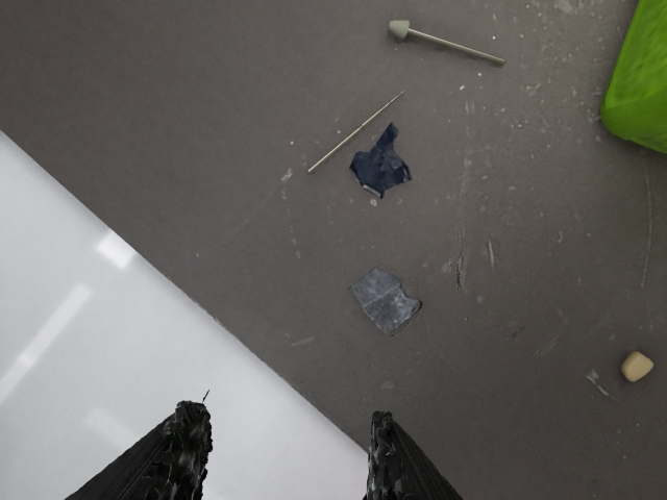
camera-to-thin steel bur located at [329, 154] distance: 0.179 m.
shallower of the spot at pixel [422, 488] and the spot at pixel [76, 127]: The spot at pixel [422, 488].
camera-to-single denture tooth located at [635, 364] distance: 0.194 m.
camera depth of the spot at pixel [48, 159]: 0.176 m.
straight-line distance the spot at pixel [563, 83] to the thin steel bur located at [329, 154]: 0.090 m.
